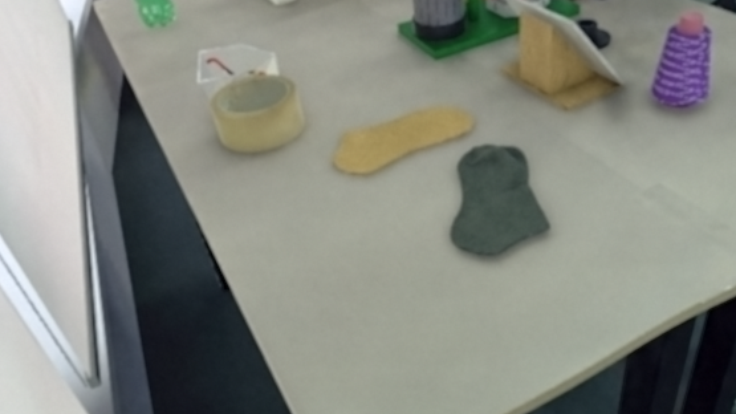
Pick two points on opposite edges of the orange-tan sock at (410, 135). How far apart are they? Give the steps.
True size ≈ 17.7 cm
Edges: (332, 159), (471, 118)
Size in the image = √((471 − 332)² + (159 − 118)²) = 145 px
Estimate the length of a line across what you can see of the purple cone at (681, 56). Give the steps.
True size ≈ 10.4 cm
Edges: (678, 107), (684, 13)
Size in the image = √((684 − 678)² + (107 − 13)²) = 94 px
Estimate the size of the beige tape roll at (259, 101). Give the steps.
True size ≈ 10.3 cm
Edges: (217, 126), (298, 99)
Size in the image = √((298 − 217)² + (126 − 99)²) = 85 px
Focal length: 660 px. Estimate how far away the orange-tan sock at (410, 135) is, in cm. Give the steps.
Distance = focal length × true size / size in the image = 660 × 17.7 / 145 = 80.6 cm
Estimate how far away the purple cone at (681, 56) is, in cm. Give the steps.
Distance = focal length × true size / size in the image = 660 × 10.4 / 94 = 73.0 cm
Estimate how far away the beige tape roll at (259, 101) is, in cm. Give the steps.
Distance = focal length × true size / size in the image = 660 × 10.3 / 85 = 80.0 cm
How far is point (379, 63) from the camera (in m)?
0.959
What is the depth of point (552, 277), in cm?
58.8
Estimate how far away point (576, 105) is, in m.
0.803
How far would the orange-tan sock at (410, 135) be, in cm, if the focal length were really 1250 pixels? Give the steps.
Distance = focal length × true size / size in the image = 1250 × 17.7 / 145 = 152.6 cm
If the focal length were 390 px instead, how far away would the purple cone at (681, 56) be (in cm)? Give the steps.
Distance = focal length × true size / size in the image = 390 × 10.4 / 94 = 43.1 cm
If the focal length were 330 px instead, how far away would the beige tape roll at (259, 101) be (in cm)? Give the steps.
Distance = focal length × true size / size in the image = 330 × 10.3 / 85 = 40.0 cm
